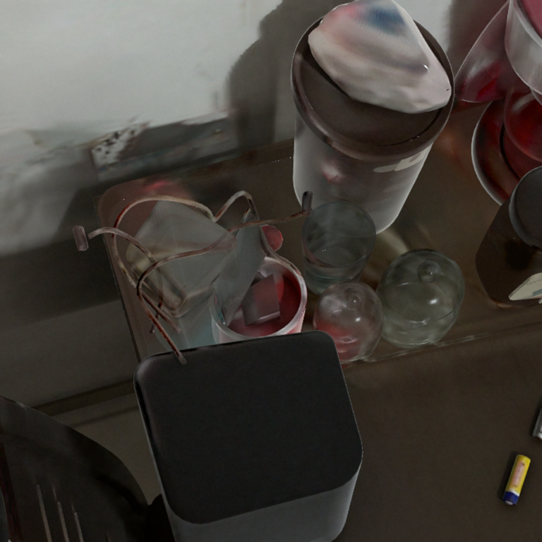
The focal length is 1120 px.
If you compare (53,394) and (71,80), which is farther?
(53,394)

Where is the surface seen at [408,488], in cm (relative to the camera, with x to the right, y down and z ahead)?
(13.8, 21.8, 112.7)

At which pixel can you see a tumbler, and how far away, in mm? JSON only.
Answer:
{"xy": [335, 243], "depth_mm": 1210}

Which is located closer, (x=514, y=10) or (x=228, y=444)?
(x=228, y=444)

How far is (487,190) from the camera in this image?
1249 mm

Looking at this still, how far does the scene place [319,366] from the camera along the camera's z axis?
3.160 ft

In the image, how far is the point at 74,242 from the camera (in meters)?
1.410

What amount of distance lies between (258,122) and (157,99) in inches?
5.90

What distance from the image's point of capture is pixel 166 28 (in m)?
1.068

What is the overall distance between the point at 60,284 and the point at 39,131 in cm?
38.6

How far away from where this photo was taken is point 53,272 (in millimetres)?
1470

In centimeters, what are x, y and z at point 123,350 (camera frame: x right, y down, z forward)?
(-23.7, 12.8, 180.5)

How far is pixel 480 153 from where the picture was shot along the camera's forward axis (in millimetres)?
1245

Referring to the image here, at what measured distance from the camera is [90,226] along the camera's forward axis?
1.386 metres

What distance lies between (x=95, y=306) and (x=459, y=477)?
671mm

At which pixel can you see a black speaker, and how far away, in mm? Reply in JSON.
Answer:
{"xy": [269, 467], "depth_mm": 928}

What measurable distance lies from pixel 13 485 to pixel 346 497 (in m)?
0.287

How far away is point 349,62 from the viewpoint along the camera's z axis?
1014mm

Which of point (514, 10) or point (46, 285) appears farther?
point (46, 285)
